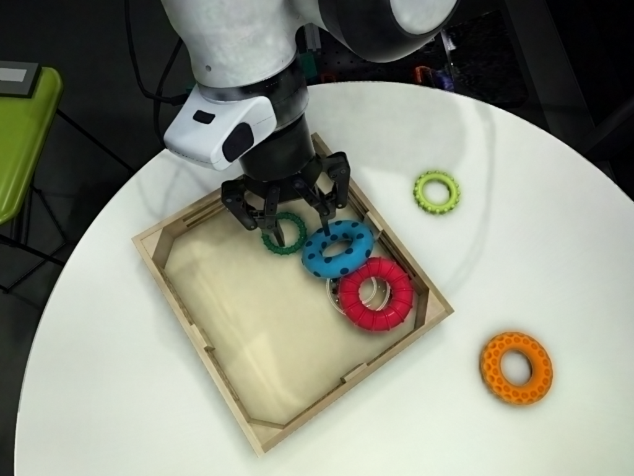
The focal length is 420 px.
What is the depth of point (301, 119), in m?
0.377
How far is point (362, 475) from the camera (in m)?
0.496
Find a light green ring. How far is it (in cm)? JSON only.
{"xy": [423, 180], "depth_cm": 61.2}
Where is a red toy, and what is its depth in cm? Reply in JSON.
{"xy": [395, 273], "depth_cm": 52.3}
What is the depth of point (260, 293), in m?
0.559
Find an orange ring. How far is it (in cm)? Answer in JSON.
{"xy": [513, 393], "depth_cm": 51.2}
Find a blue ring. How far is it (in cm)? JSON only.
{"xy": [311, 250], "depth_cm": 53.8}
